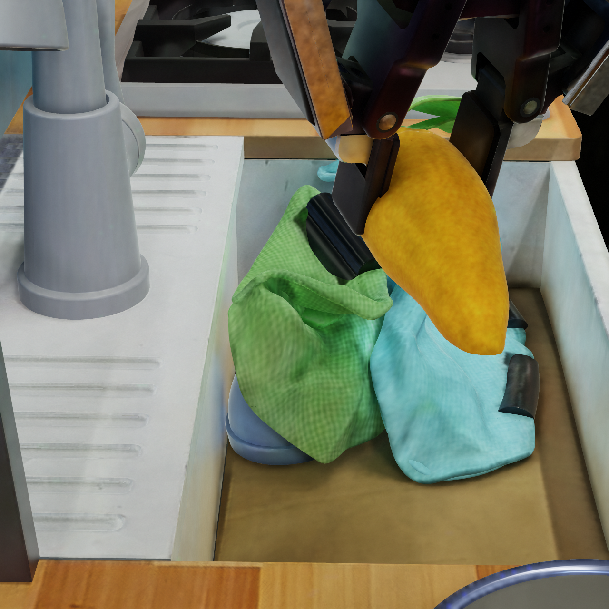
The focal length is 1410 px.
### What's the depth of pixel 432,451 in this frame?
roughly 57 cm

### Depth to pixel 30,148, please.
roughly 50 cm

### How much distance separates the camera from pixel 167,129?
roughly 69 cm

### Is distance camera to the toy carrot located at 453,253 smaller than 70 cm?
yes

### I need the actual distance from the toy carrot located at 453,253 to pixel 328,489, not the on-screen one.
roughly 21 cm

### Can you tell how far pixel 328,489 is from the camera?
roughly 58 cm

